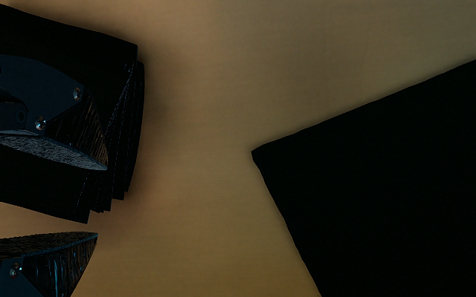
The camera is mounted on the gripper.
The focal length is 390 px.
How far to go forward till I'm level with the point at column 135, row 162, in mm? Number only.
215
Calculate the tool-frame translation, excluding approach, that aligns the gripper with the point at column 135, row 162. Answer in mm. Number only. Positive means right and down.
-61, -50
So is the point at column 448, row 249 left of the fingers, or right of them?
right
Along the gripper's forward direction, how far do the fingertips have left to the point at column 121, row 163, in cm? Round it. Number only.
20
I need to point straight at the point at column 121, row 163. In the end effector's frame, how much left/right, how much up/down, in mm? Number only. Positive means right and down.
-73, -48
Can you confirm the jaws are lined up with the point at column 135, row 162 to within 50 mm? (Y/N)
N
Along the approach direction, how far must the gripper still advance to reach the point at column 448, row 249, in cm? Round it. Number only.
26
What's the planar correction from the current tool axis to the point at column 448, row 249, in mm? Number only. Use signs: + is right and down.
270, 42
